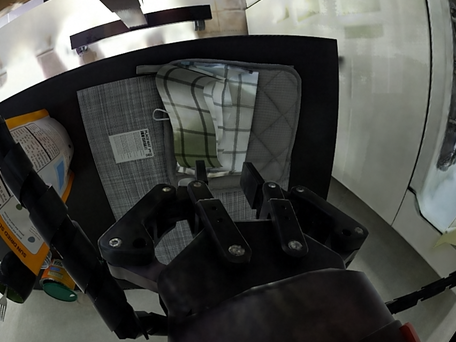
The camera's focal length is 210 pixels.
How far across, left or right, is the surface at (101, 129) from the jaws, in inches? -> left 6.0 in
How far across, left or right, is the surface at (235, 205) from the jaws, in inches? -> right 2.3 in
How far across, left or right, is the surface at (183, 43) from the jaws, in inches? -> left 1.2 in
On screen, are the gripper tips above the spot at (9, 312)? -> yes
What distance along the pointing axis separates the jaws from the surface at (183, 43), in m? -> about 0.146 m
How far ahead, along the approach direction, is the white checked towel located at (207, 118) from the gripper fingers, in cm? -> about 12.9 cm
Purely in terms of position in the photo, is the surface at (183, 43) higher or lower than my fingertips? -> higher
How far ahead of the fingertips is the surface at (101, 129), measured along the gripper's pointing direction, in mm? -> about 134 mm
